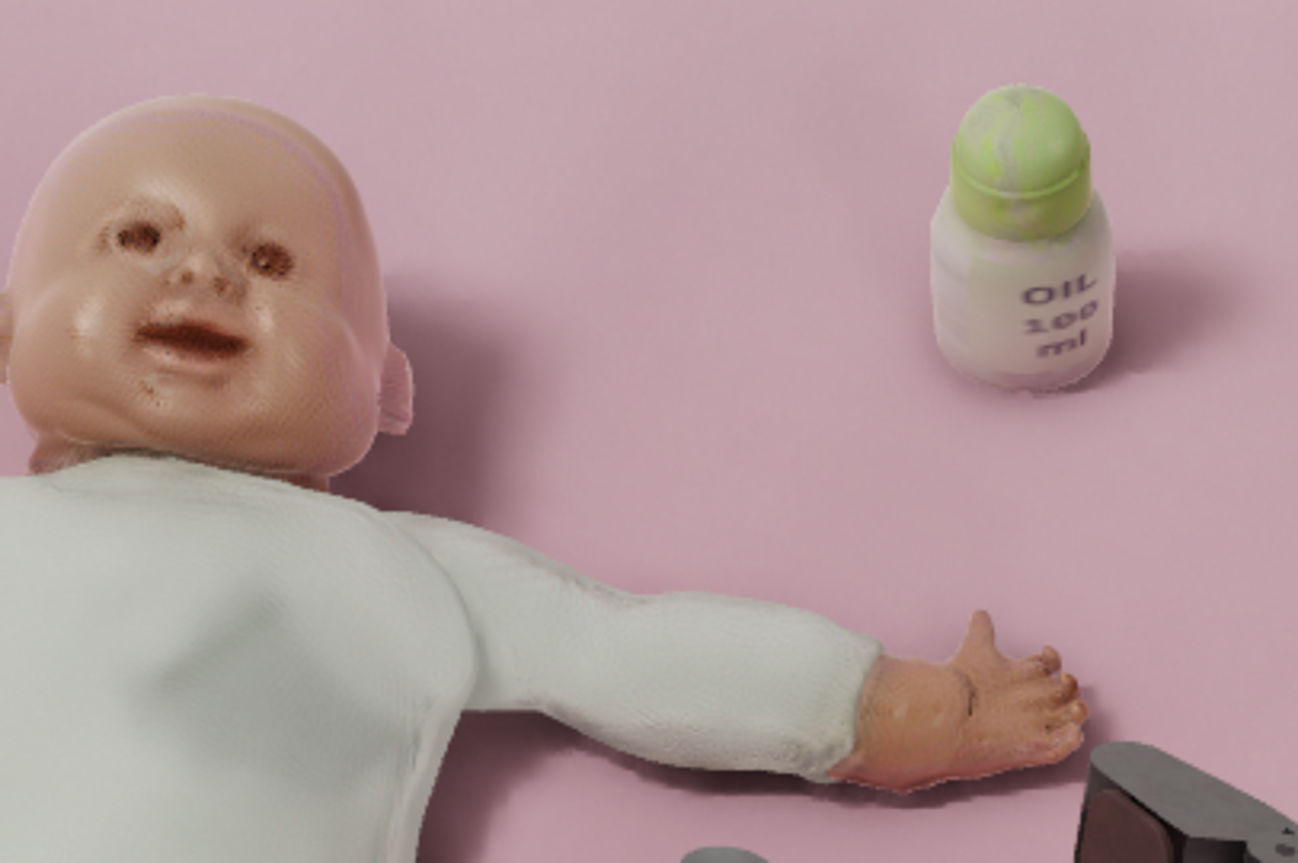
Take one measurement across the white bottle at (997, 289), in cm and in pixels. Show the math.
Real size: about 5.4 cm
Opposite edges: (934, 289), (1112, 289)
Apparent size = 1112 - 934 = 178 px
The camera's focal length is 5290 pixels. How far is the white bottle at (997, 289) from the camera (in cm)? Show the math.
Depth = focal length * real size / apparent size = 5290 * 5.4 / 178 = 160.5 cm
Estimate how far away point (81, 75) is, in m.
1.73
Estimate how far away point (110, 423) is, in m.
1.51
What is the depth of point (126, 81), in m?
1.73
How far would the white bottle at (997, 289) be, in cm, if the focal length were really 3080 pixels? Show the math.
Depth = focal length * real size / apparent size = 3080 * 5.4 / 178 = 93.4 cm
